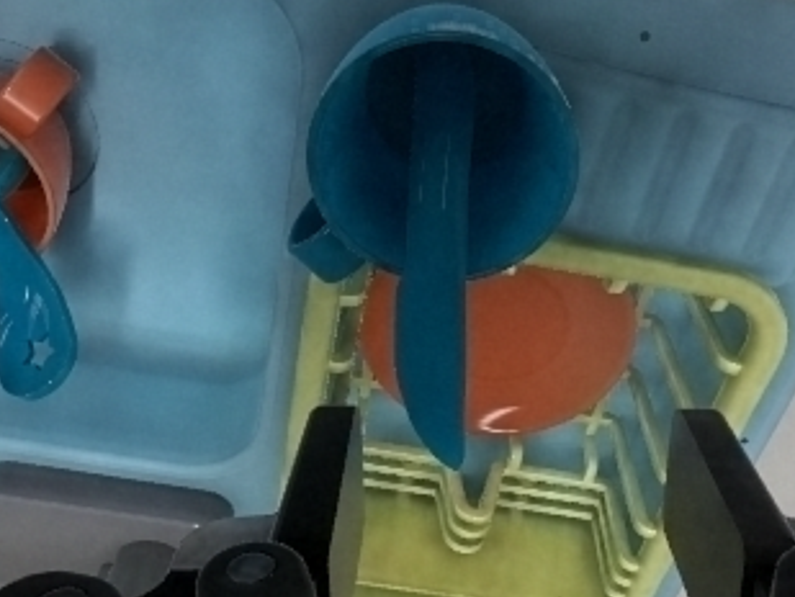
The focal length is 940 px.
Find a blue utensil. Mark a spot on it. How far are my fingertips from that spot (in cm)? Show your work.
Where the fingertips would meet: pixel (511, 451), depth ≈ 14.7 cm
Blue utensil: pixel (443, 320), depth ≈ 21.4 cm
Forward = object depth - fingertip depth = 21.4 - 14.7 = 6.7 cm
Right of the fingertips ≈ -1.1 cm
Down from the fingertips ≈ -2.3 cm
Straight-line distance = sqrt(forward^2 + right^2 + down^2) = sqrt(6.7^2 + (-1.1)^2 + (-2.3)^2) = 7.2 cm
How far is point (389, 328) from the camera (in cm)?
34.3
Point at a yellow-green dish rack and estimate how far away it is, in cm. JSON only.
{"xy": [472, 557], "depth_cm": 36.1}
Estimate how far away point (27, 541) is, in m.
0.318
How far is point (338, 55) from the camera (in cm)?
23.2
